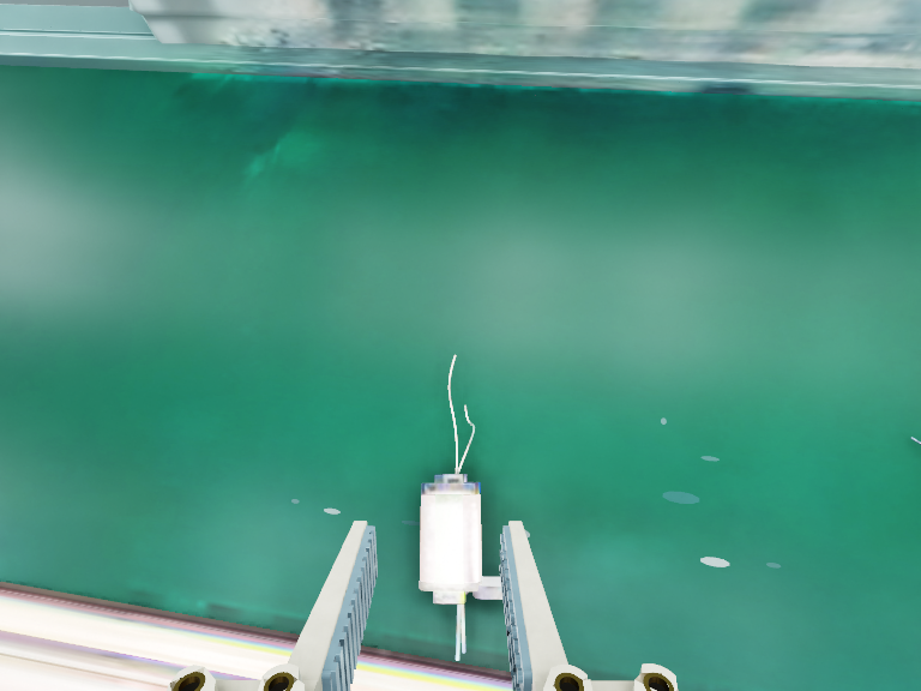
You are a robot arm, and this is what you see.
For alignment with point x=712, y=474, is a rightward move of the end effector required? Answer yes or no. Yes
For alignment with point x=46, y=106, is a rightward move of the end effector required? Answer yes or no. No
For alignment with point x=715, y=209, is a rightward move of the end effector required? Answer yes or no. Yes
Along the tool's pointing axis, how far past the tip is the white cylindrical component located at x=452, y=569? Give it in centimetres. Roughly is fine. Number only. 2
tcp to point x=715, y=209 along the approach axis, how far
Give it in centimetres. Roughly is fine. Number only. 11
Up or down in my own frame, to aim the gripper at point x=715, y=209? up
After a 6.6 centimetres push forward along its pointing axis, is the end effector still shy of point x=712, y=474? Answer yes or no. No
